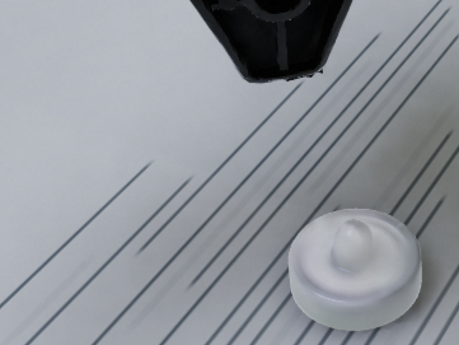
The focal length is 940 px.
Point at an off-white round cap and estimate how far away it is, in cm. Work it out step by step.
Pixel: (347, 278)
Opposite edges: (288, 269), (421, 269)
Size in the image = 421 - 288 = 133 px
True size ≈ 2.9 cm
Distance from the camera = focal length × true size / size in the image = 940 × 2.9 / 133 = 20.5 cm
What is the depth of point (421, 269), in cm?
21.0
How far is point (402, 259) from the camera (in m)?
0.20
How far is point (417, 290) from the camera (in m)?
0.21
